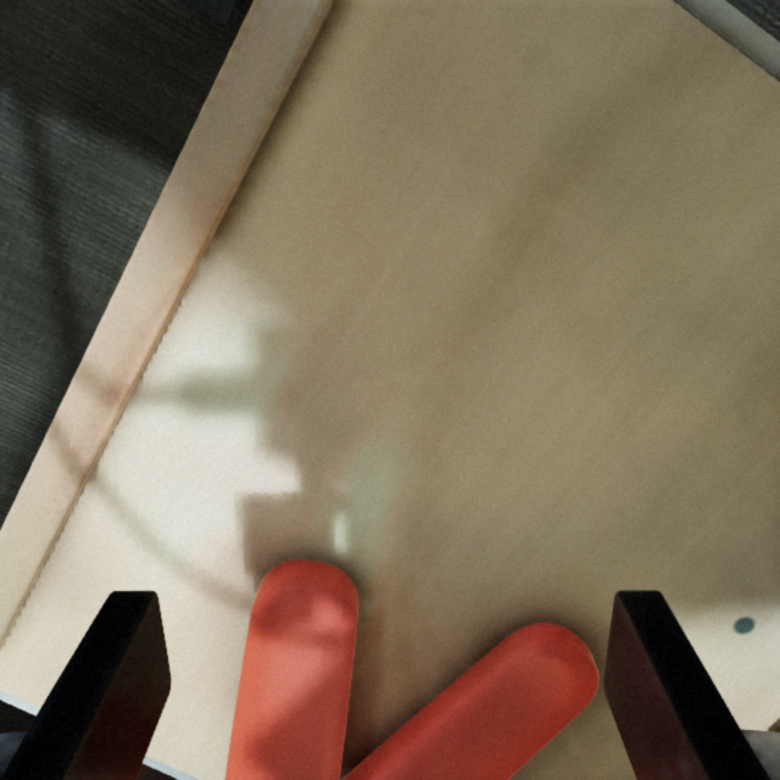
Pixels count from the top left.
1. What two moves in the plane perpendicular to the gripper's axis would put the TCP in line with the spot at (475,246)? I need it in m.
right: 0.027 metres / up: 0.048 metres
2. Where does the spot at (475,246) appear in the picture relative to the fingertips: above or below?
above
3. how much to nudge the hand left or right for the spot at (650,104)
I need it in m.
right: 0.075 metres
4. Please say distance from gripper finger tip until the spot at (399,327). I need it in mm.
approximately 112 millimetres
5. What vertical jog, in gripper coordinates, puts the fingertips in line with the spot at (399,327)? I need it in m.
up: 0.022 metres
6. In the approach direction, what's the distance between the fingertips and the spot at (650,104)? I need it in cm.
approximately 10.8 centimetres
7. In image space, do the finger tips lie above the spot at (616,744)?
yes
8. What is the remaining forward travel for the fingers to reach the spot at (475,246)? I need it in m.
approximately 0.109 metres
